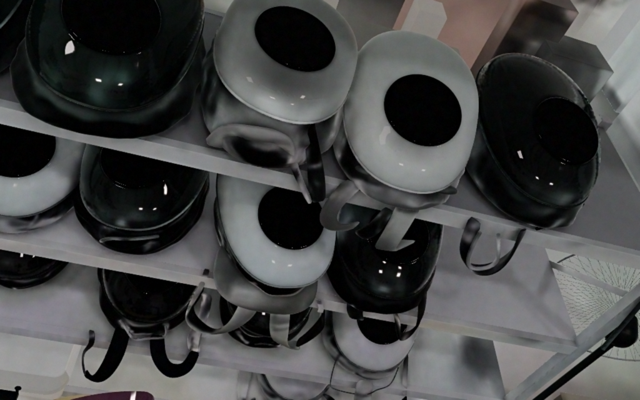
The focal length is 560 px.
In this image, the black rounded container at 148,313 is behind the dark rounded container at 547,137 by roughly 0.43 metres.
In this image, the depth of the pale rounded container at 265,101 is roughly 1.11 metres.
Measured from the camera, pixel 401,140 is 1.19 metres away.
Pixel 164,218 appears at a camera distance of 1.39 metres.
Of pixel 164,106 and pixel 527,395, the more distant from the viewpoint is pixel 527,395.
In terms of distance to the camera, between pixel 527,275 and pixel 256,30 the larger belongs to pixel 527,275.
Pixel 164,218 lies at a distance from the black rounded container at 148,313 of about 0.47 metres.
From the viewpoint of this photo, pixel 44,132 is 1.16 metres away.
